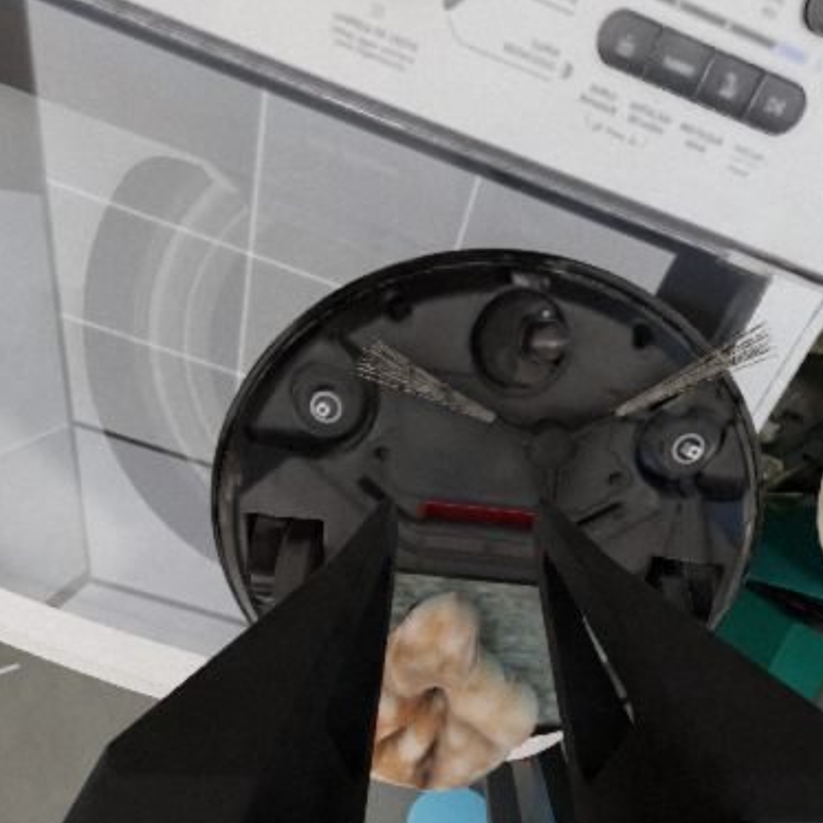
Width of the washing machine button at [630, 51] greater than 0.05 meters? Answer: Nope.
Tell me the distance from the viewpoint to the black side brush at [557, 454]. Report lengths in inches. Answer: 6.9 inches.
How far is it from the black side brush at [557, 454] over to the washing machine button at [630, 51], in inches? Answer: 7.6 inches.
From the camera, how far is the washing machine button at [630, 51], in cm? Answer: 18.5 centimeters.
